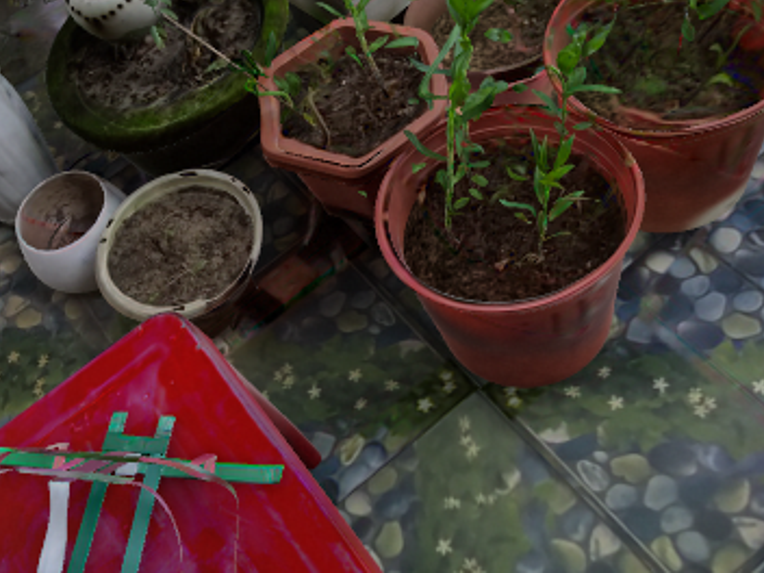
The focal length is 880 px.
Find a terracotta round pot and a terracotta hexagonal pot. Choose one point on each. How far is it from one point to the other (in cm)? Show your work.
Terracotta round pot: pixel (569, 315), depth ~ 109.8 cm
Terracotta hexagonal pot: pixel (322, 139), depth ~ 125.1 cm
Offset across the image ~ 39.3 cm
Depth offset = 125.1 - 109.8 = 15.3 cm
Straight-line distance = sqrt(offset across the image**2 + depth offset**2) = sqrt(39.3**2 + 15.3**2) = 42.2 cm
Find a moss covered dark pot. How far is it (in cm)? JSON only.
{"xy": [81, 57], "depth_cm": 150.2}
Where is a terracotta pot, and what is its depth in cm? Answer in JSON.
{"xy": [691, 157], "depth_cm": 117.0}
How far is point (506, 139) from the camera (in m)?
1.253
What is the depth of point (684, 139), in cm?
113.1
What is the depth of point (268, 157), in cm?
124.1
